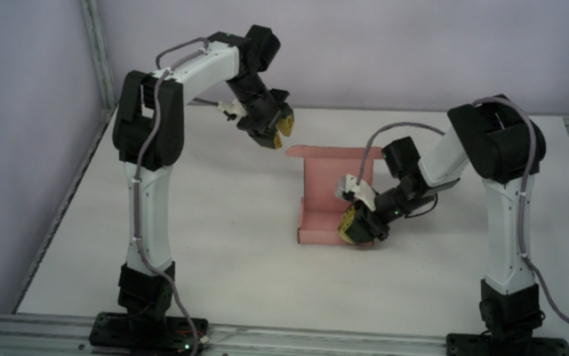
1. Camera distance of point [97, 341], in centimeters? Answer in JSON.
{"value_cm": 131}
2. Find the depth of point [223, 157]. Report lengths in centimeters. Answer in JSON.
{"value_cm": 177}
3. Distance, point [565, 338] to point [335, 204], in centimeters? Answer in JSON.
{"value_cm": 51}
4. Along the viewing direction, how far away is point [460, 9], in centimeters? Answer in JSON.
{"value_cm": 175}
